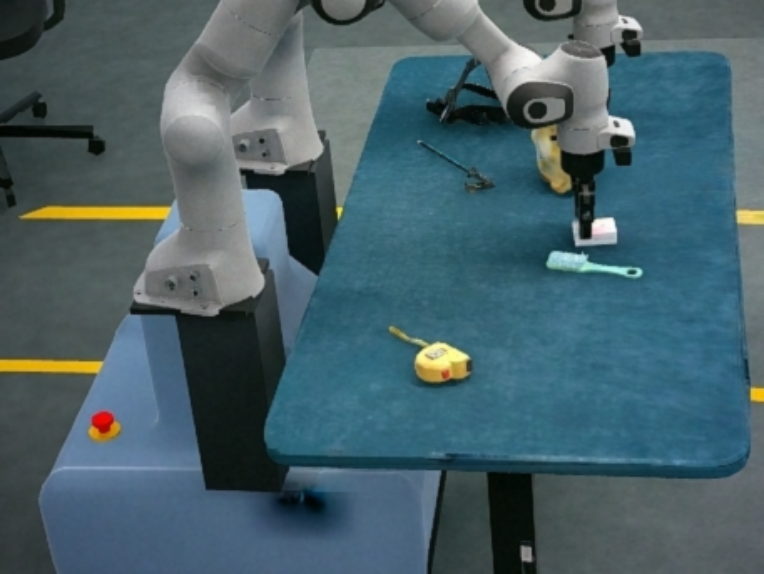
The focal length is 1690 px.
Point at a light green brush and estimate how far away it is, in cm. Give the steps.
Location: (572, 265)
Opposite edges: (548, 258), (641, 270)
Size in the image = √((641 − 548)² + (270 − 258)²) = 94 px
Actual size ≈ 15.9 cm
Distance = focal length × actual size / size in the image = 1690 × 15.9 / 94 = 285.9 cm
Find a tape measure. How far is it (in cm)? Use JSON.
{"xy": [442, 360], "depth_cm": 261.0}
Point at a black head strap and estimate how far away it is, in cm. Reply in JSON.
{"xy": [443, 107], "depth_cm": 339.3}
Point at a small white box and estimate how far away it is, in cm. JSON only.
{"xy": [602, 236], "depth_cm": 293.8}
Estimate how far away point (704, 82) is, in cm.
348.0
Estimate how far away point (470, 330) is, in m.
2.744
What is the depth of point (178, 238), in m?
2.840
